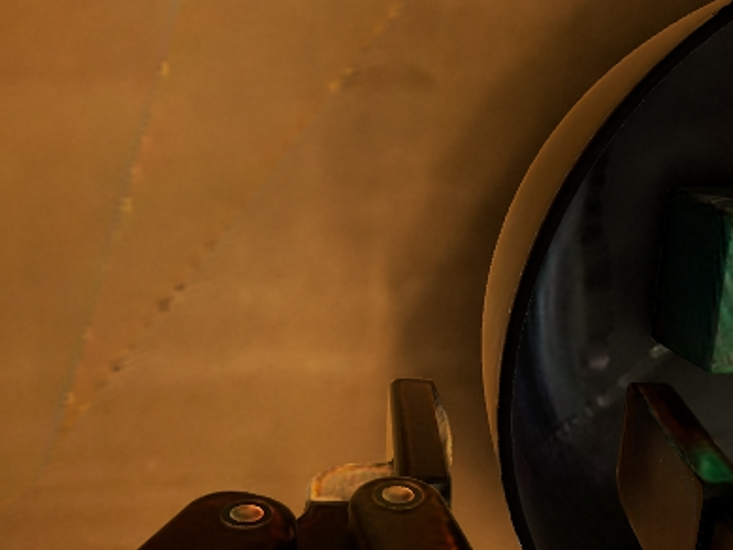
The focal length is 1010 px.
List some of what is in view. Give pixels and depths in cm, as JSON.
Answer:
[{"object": "green block", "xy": [726, 245], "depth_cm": 22.9}]

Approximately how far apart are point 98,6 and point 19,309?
0.230 ft

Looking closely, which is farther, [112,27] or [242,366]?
[242,366]

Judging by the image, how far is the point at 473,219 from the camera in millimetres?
248

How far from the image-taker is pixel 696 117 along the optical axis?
24.8 cm

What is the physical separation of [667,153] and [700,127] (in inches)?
0.40

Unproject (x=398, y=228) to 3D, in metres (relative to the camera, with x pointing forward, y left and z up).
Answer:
(0.244, -0.008, 0.011)

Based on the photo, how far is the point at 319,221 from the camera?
23.9cm

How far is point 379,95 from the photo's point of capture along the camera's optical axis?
0.233m

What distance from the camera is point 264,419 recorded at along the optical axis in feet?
0.820

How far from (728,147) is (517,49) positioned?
60 mm

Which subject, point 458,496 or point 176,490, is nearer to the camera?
point 176,490

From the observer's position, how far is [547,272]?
9.75 inches

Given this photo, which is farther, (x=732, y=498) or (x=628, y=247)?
(x=628, y=247)

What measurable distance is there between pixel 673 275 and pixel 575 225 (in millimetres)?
28

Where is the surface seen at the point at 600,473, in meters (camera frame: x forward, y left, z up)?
(0.262, -0.060, -0.051)

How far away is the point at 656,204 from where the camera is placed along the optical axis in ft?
0.831

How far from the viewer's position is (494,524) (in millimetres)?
276
